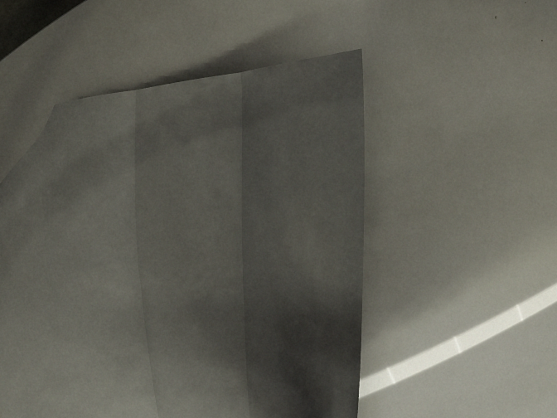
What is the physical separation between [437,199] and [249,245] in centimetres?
7.1

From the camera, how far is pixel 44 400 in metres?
0.172

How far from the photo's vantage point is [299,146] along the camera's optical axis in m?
0.126

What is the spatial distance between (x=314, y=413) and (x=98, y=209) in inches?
4.28

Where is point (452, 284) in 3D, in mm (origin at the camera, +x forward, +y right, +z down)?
(156, 66, 29)

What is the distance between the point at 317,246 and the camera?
124 millimetres

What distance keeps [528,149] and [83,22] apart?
188 millimetres

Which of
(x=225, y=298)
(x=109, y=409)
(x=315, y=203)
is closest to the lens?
(x=315, y=203)

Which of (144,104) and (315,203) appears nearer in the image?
(315,203)

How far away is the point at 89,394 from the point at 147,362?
0.036 m

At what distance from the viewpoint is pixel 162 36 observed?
0.158m

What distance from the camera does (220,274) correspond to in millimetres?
146

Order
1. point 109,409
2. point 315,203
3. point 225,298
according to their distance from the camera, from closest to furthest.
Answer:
point 315,203 → point 225,298 → point 109,409

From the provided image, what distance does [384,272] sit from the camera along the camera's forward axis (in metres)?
0.158

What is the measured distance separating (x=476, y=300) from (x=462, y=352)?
0.072ft

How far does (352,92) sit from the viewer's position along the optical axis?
0.114m

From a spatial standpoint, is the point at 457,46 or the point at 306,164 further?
the point at 457,46

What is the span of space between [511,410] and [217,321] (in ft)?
0.433

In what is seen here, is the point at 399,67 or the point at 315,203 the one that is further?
the point at 399,67

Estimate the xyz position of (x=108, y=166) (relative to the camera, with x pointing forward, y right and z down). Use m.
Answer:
(0.159, -0.066, -0.017)

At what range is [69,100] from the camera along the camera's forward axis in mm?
163

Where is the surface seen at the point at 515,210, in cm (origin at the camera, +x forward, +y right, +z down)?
(15.2, 9.2, 0.0)

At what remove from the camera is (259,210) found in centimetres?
13.6
